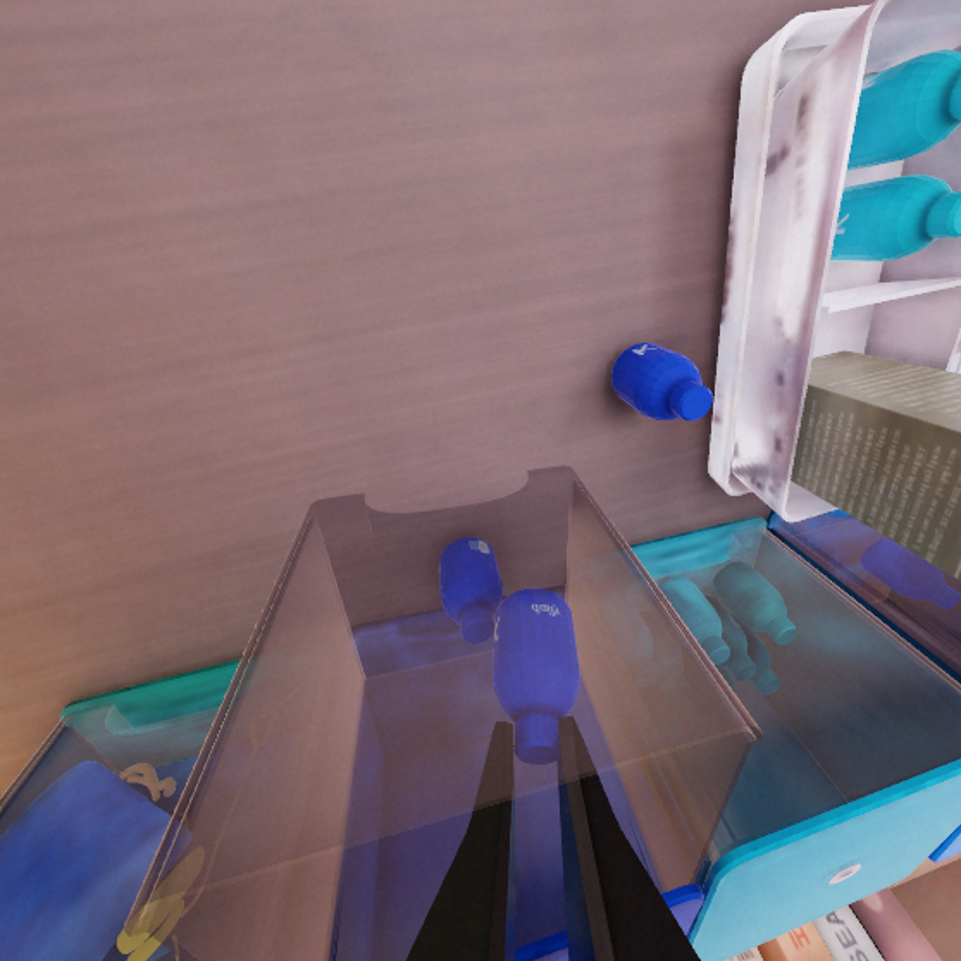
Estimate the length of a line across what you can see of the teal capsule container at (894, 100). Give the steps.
Real span ≈ 2.7 cm
Opposite edges: (891, 67), (925, 151)
Span in pixels = √((925 − 891)² + (151 − 67)²) = 91 px
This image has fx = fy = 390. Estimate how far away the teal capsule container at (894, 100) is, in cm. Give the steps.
Distance = focal length × real span / span in pixels = 390 × 2.7 / 91 = 11.6 cm
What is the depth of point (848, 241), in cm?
14.1
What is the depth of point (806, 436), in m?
0.158
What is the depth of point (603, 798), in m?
0.084
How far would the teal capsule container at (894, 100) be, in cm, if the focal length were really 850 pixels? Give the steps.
Distance = focal length × real span / span in pixels = 850 × 2.7 / 91 = 25.2 cm
